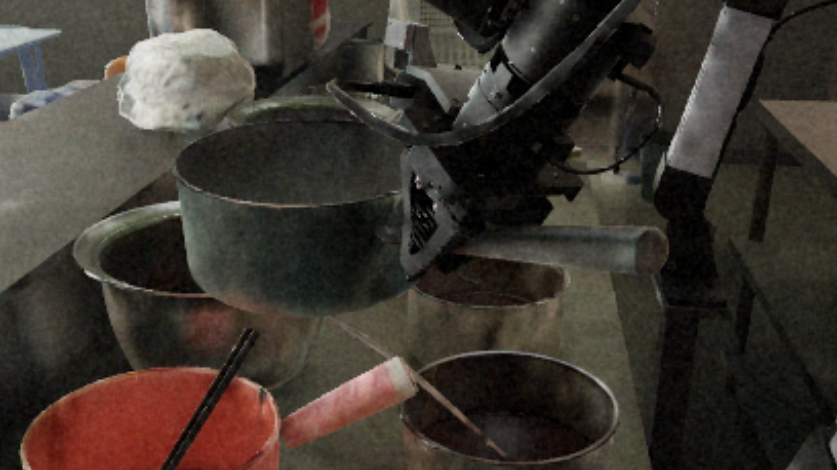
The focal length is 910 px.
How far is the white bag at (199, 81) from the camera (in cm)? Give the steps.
Physical size: about 20.5 cm
Opposite edges: (121, 81), (253, 81)
Size in the image = 253 - 121 = 132 px
Depth = focal length * physical size / size in the image = 910 * 20.5 / 132 = 141.3 cm
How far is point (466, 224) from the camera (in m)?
0.50
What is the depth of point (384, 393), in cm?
68.9
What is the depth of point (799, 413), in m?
2.19
